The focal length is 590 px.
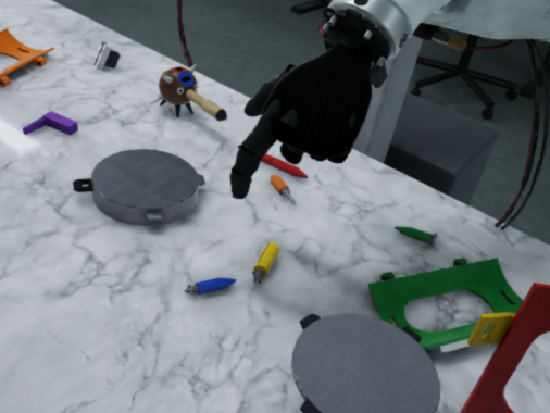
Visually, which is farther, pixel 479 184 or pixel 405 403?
pixel 479 184

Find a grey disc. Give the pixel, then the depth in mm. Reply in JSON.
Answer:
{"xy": [141, 174], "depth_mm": 737}

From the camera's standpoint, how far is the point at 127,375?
53.2cm

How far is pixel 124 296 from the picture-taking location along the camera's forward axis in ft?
1.993

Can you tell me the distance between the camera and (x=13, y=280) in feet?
1.968

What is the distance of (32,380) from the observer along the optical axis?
0.512m

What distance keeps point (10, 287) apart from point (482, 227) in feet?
1.957

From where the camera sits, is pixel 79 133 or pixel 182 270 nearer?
pixel 182 270

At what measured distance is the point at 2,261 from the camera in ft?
2.031

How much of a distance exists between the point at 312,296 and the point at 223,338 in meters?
0.119

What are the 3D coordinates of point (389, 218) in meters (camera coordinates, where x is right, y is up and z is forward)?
(0.154, -0.017, 0.795)

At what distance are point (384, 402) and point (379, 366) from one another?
3.7cm

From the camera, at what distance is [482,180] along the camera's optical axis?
7.942 feet

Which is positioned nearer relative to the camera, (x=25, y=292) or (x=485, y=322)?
(x=485, y=322)

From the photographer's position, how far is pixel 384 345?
1.782ft

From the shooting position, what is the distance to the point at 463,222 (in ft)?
2.682

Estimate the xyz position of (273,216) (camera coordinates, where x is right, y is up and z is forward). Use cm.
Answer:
(-0.2, -1.3, 75.7)

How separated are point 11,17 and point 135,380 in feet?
2.925

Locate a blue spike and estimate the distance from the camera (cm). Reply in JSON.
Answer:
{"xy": [219, 286], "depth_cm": 62.7}

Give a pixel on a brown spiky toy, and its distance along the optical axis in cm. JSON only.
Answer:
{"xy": [173, 84], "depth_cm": 89.0}
